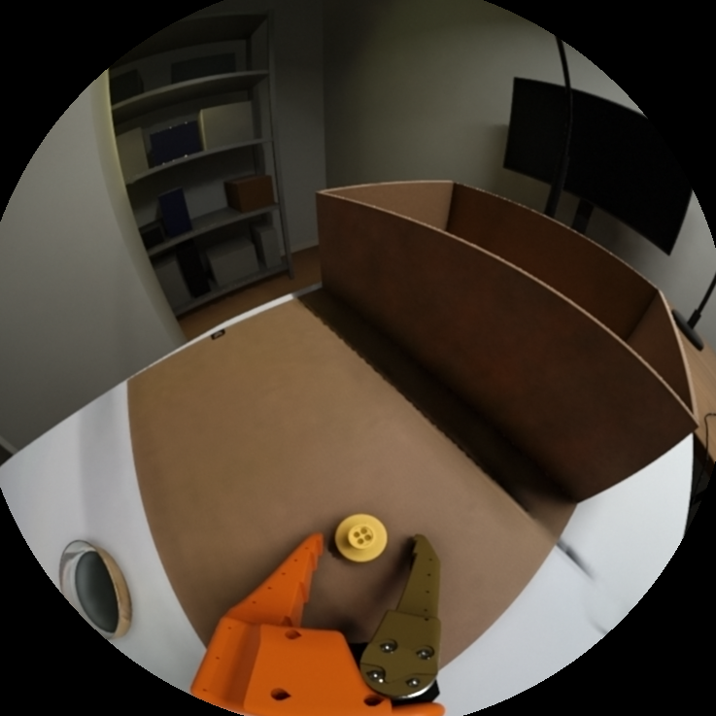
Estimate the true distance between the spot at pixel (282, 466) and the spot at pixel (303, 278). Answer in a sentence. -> Measured in 3D, the distance from the spot at pixel (282, 466) to the spot at pixel (303, 278) is 1690 millimeters.
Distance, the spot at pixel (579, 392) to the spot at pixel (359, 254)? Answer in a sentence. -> The distance of the spot at pixel (579, 392) from the spot at pixel (359, 254) is about 175 millimeters.
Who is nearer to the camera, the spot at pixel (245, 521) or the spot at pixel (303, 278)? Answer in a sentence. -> Between the spot at pixel (245, 521) and the spot at pixel (303, 278), the one more in the foreground is the spot at pixel (245, 521).
